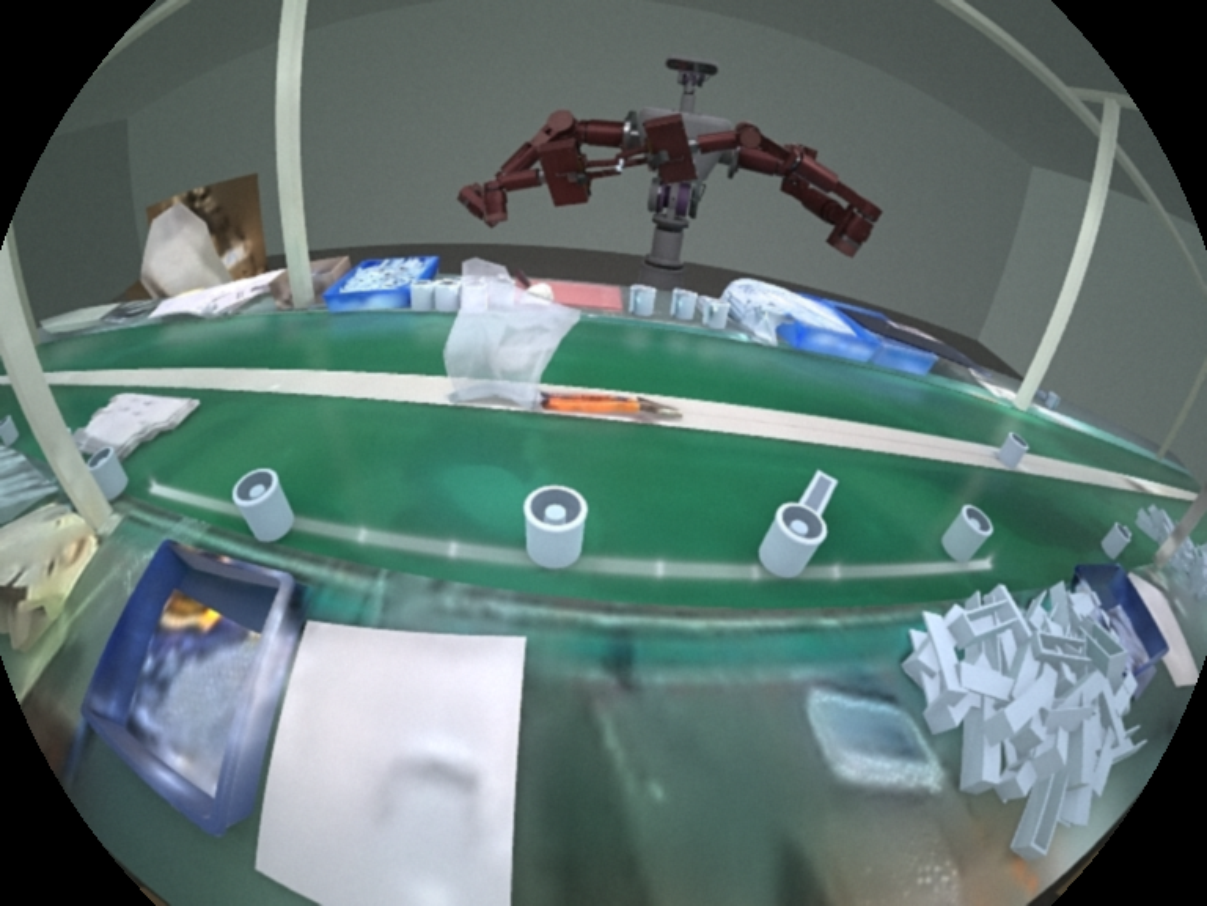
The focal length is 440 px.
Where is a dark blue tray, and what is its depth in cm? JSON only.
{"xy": [222, 587], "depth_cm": 29.9}
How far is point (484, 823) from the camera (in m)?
0.201
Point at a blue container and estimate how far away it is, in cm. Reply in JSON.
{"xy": [898, 357], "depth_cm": 90.2}
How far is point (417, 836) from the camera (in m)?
0.184
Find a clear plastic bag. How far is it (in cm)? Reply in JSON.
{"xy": [478, 360], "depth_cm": 53.0}
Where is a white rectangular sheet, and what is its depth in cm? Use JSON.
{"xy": [373, 795], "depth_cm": 19.9}
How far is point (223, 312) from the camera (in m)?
0.801
